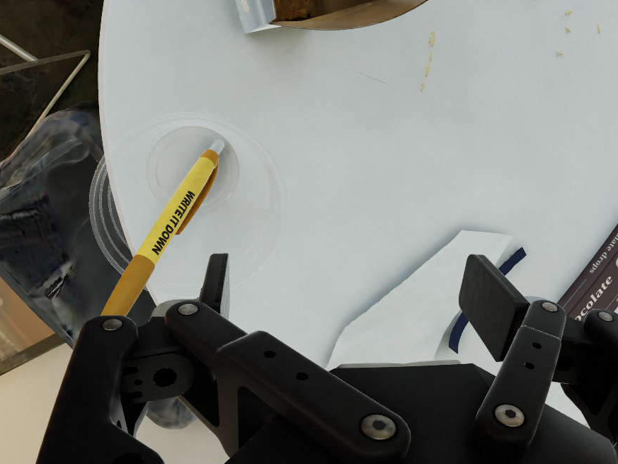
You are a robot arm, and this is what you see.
> What distance is the yellow pen seen at (190, 186) from the robot's fingertips?
about 0.103 m
> What distance is the dark flat package seen at (594, 287) from the robot's fingertips?
about 0.310 m
> What distance is pixel (403, 254) from the robot's fingertips?
about 0.161 m
> What distance is pixel (362, 123) from the robot's fingertips?
about 0.136 m
